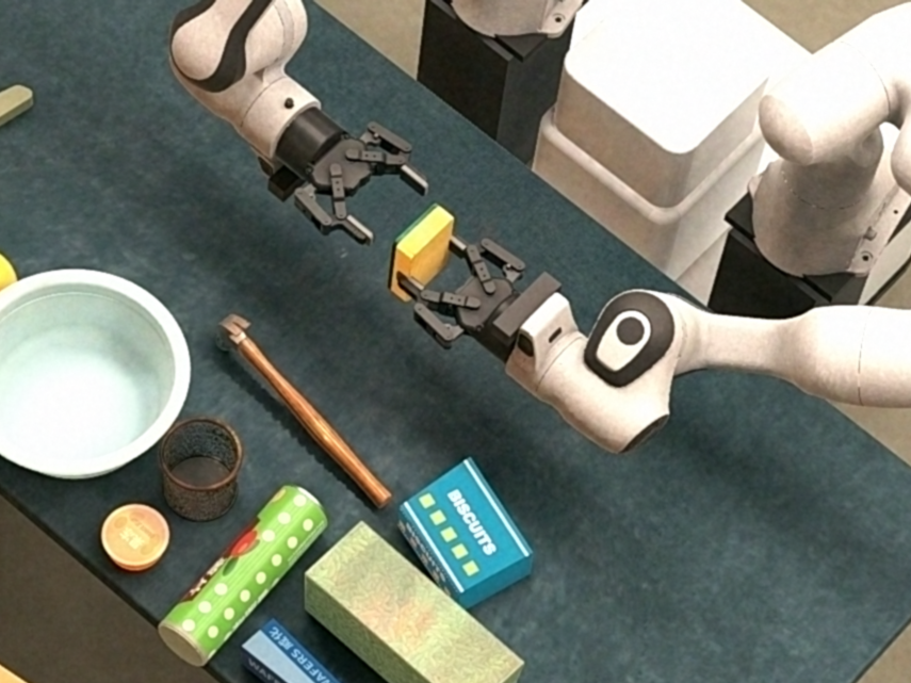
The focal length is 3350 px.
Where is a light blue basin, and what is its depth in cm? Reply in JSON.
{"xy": [87, 393], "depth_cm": 397.6}
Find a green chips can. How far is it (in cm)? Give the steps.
Pixel: (306, 516)
Edges: (190, 634), (313, 497)
Size in the image = √((313 − 190)² + (634 − 497)²) = 184 px
Actual size ≈ 22.0 cm
Depth = focal length × actual size / size in the image = 3350 × 22.0 / 184 = 400.5 cm
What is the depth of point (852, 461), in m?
4.001
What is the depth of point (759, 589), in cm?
391.8
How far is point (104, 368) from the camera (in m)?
3.993
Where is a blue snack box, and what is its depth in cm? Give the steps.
Pixel: (498, 557)
Edges: (429, 485), (499, 590)
Size in the image = √((499 − 429)² + (590 − 485)²) = 126 px
Actual size ≈ 14.6 cm
Depth = focal length × actual size / size in the image = 3350 × 14.6 / 126 = 388.2 cm
